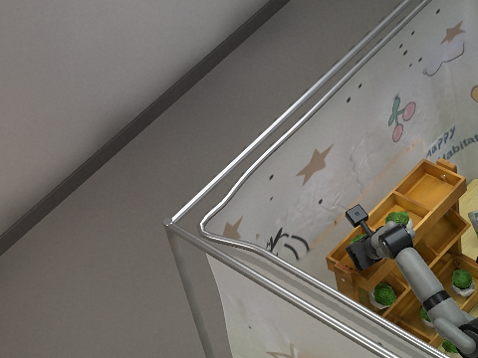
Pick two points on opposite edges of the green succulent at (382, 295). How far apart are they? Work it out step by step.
Actual span ≈ 6.7 cm
Edges: (372, 305), (392, 287)
Span in the image = √((392 − 372)² + (305 − 287)²) = 27 px
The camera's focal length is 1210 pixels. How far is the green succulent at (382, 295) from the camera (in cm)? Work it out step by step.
Distance = focal length × actual span / span in the image = 1210 × 6.7 / 27 = 300.3 cm
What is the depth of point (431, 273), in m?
2.69
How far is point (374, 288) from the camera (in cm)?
308.7
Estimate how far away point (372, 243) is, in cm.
283.2
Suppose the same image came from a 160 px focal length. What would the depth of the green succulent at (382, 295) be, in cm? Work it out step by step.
Distance = focal length × actual span / span in the image = 160 × 6.7 / 27 = 39.7 cm
